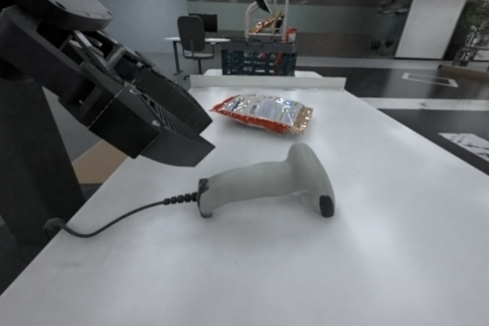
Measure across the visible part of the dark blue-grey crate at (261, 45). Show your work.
Real size ≈ 33.0 cm
Edges: (221, 55), (296, 58)
Apparent size = √((296 - 221)² + (58 - 55)²) = 75 px
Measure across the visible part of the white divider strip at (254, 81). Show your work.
Real size ≈ 59.8 cm
Edges: (190, 81), (344, 83)
Apparent size = √((344 - 190)² + (83 - 81)²) = 154 px
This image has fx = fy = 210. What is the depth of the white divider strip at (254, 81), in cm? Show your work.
Distance = focal length · real size / apparent size = 210 · 59.8 / 154 = 81.5 cm
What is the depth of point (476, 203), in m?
0.290
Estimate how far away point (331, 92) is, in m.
0.813
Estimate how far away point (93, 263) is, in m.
0.201
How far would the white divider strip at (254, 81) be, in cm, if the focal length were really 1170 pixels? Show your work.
Distance = focal length · real size / apparent size = 1170 · 59.8 / 154 = 454.3 cm
